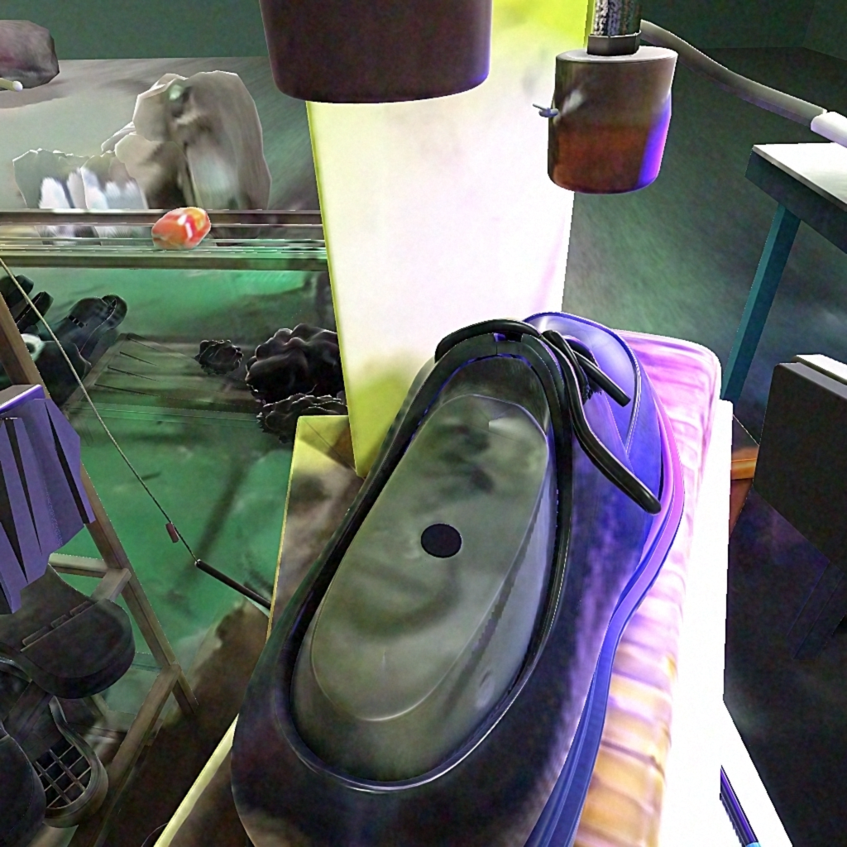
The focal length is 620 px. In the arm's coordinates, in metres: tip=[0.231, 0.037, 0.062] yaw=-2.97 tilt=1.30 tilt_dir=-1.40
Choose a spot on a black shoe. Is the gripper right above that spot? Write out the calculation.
Black shoe: pixel (446, 688)
Where the gripper would land: (427, 654)
Gap right in the image ≈ 0.003 m
Gap up in the image ≈ -0.005 m
Image right, in the arm's axes = (cos(yaw), sin(yaw)) = (cos(-2.97), sin(-2.97)) = (-0.985, -0.171)
Image up, in the arm's axes = (-sin(yaw), cos(yaw)) = (0.171, -0.985)
Move = gap right * image right + gap up * image up = 0.003 * (-0.985, -0.171) + (-0.005) * (0.171, -0.985) = (-0.004, 0.004) m
Goal = tip + move = (0.231, 0.037) + (-0.004, 0.004) = (0.227, 0.041) m
Distance to move = sqrt((-0.004)^2 + 0.004^2) = 0.006 m
Lined up (within 0.02 m)? 0.006 < 0.02, so yes
